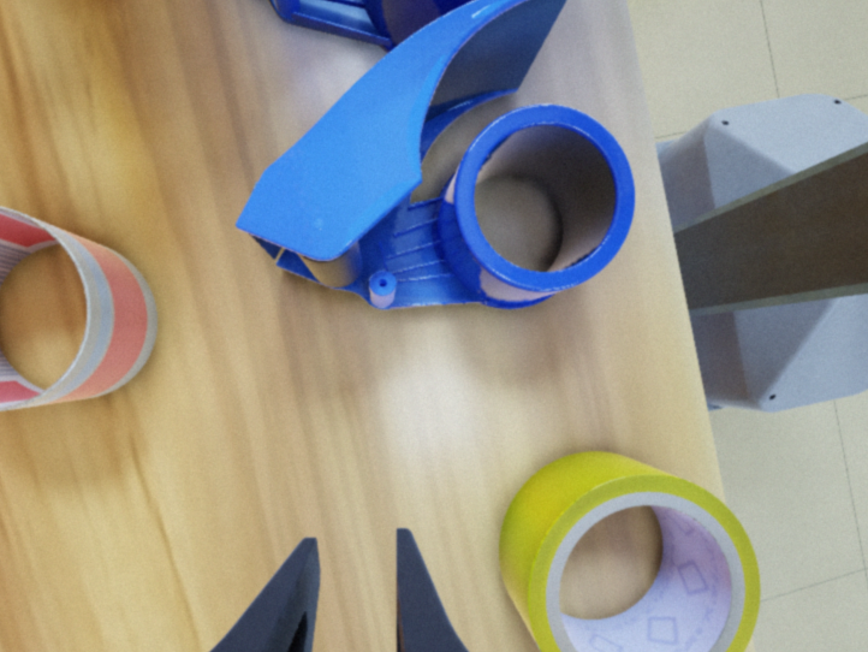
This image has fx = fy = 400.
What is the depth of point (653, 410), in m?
0.212
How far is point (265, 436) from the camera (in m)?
0.203
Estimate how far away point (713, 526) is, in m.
0.171
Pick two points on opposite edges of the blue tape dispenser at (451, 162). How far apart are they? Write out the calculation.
Physical span ~ 14.3 cm
Edges: (237, 220), (599, 123)
Span in the image = sqrt((599 - 237)**2 + (220 - 123)**2) = 375 px
